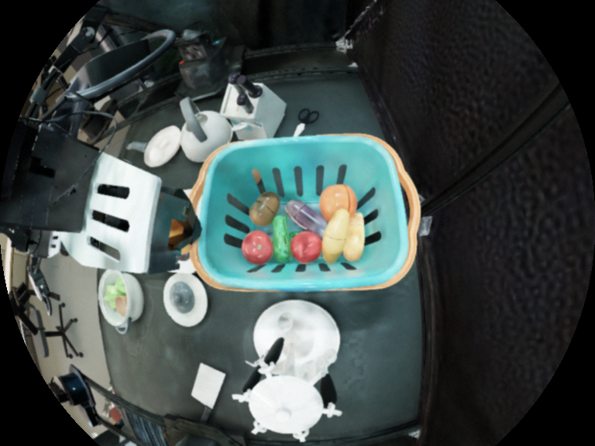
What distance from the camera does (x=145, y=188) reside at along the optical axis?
67 millimetres

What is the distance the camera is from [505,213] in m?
0.137

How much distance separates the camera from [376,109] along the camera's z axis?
39.4 cm

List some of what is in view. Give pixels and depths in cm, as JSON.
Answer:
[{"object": "white dish", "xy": [187, 321], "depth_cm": 30.2}, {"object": "brown toy food", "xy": [270, 204], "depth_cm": 31.3}]

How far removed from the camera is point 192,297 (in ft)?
1.020

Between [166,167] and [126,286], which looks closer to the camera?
[126,286]

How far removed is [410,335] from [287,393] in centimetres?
27.6

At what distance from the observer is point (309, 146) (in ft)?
0.820

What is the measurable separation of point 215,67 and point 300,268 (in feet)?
1.717

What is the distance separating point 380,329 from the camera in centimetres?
29.0

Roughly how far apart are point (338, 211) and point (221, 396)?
1.286 ft

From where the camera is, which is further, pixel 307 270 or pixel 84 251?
pixel 307 270

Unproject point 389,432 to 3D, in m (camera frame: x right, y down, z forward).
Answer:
(0.173, 0.395, 0.212)

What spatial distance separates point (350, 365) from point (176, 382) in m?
0.342

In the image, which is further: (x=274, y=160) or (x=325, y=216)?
(x=325, y=216)

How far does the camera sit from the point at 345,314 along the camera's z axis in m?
0.302

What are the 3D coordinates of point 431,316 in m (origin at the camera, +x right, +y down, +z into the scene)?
(0.230, 0.161, 0.276)

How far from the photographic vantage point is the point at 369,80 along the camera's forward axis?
0.421 m
